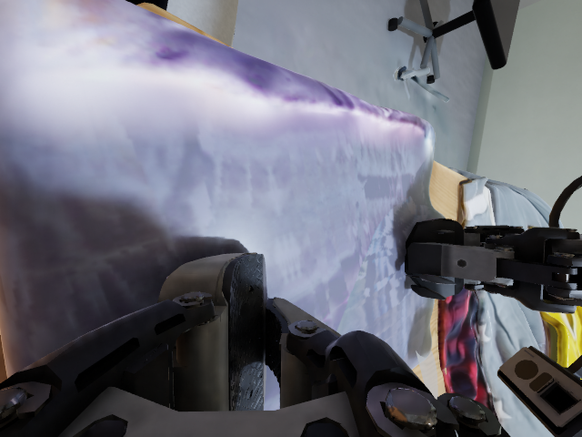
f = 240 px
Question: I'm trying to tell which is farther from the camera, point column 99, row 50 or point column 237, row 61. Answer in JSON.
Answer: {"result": "point column 237, row 61"}

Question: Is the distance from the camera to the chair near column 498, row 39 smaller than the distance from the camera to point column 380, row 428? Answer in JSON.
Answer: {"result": false}

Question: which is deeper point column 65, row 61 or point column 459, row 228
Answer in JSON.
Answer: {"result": "point column 459, row 228"}

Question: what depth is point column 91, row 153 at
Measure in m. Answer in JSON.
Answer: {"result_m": 0.069}

